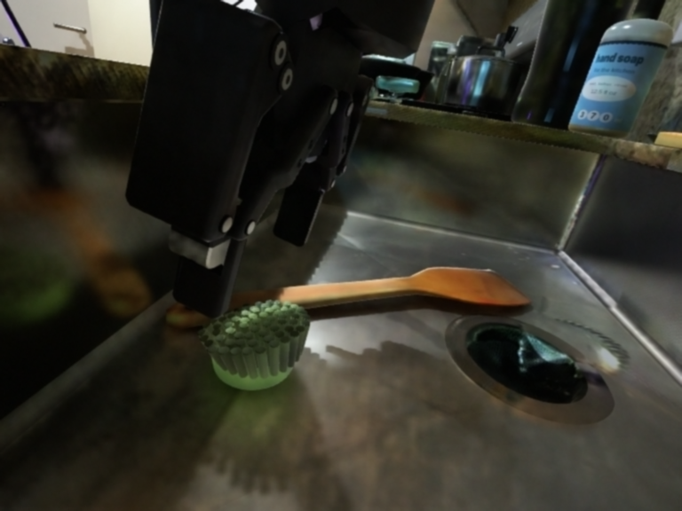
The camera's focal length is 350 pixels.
distance from camera to the blue hand soap bottle near <638, 60>	39.6 cm
range the steel pot near <484, 75> to the point at <339, 56>	96.8 cm
real distance the green scrub brush near <239, 345> to the wooden spatula near <463, 279>	24.2 cm
